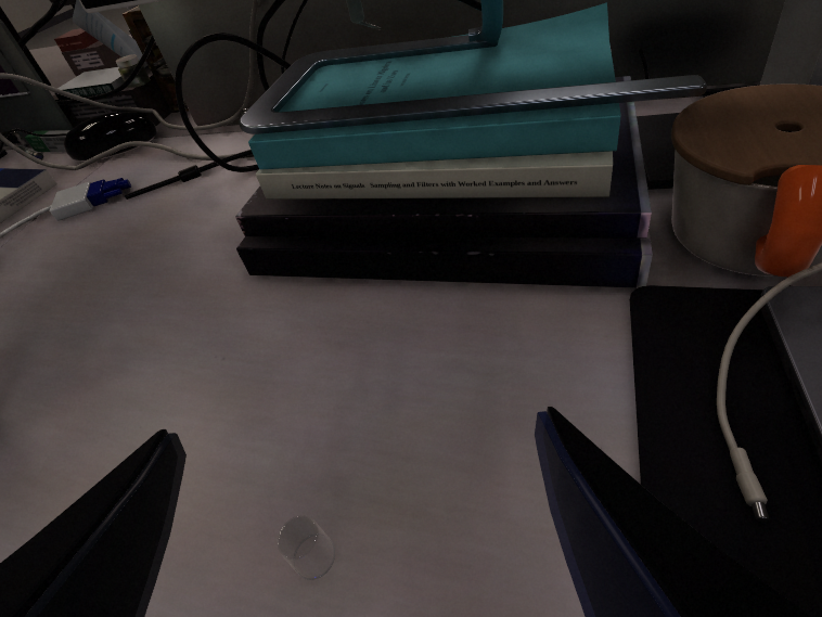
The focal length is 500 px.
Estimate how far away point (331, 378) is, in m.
0.318
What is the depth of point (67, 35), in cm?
76.4
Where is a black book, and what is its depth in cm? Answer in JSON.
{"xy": [631, 198], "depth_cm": 31.5}
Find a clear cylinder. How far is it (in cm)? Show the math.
Pixel: (311, 547)
Endpoints: (285, 522), (327, 572)
Size in the image = sqrt((327 - 285)**2 + (572 - 522)**2) = 65 px
Physical size ~ 3.1 cm
Distance from the camera = focal length * physical size / size in the image = 500 * 3.1 / 65 = 23.8 cm
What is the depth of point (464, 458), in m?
0.262
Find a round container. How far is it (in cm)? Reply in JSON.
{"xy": [754, 225], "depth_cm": 28.5}
